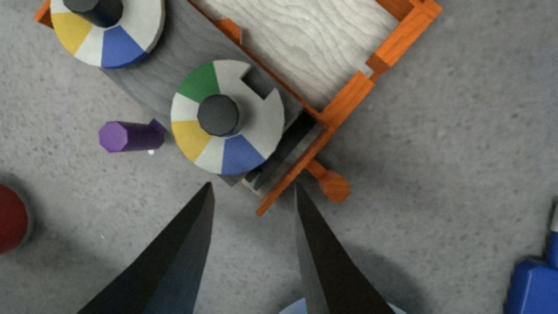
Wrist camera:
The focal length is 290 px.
Find the depth of point (125, 254). Give it in metres.
0.206

distance from camera to point (130, 261) (metres)?
0.206

Not the pixel distance, the real one: how far is point (125, 254) from point (216, 197) (metres)?
0.076

Can you tell how far point (120, 180) is from the camera (metres)?
0.203

checking depth order, point (336, 262) or point (216, 197) nearer the camera?
point (336, 262)

